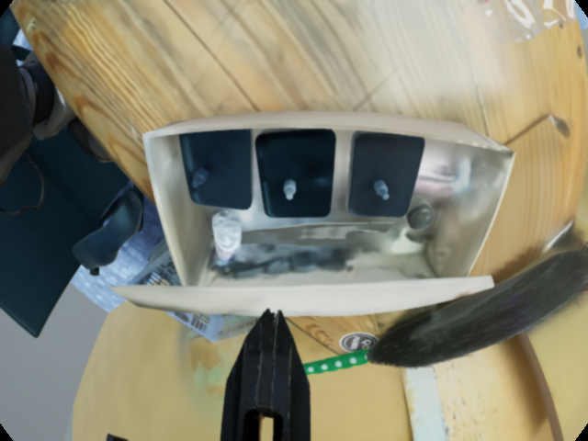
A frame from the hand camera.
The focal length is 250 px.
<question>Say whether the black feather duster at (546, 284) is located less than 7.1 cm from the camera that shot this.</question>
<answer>No.</answer>
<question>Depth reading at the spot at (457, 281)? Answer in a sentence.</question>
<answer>The distance from the camera to the spot at (457, 281) is 13 cm.</answer>
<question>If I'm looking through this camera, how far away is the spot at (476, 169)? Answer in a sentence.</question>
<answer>The camera sees the spot at (476, 169) at a depth of 13 cm.</answer>
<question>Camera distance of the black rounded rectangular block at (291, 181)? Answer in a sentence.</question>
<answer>The photo places the black rounded rectangular block at (291, 181) at a depth of 14 cm.</answer>
